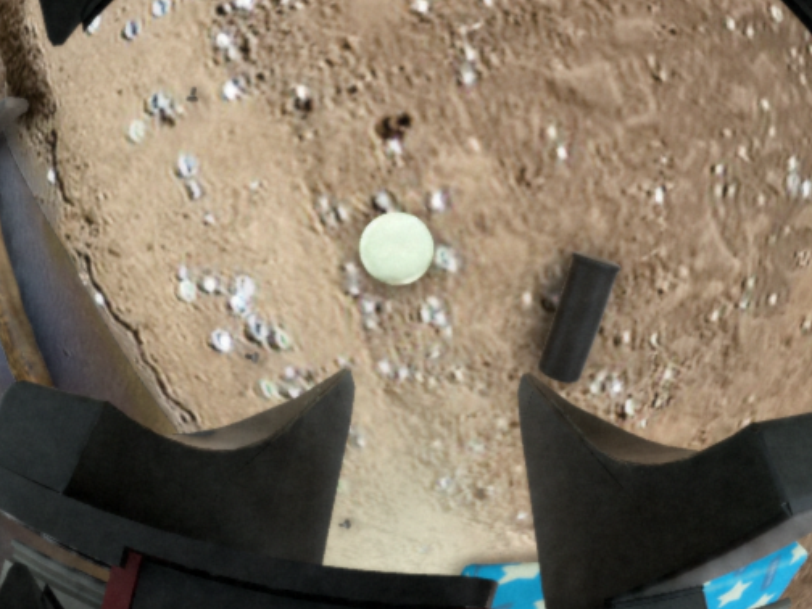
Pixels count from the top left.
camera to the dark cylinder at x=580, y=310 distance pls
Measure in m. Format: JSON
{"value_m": 0.205}

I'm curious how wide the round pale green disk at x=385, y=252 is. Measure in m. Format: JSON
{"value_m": 0.035}

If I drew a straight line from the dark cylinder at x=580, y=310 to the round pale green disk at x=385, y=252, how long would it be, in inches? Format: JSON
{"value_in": 3.8}

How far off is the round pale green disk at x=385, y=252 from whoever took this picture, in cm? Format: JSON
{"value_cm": 21.3}

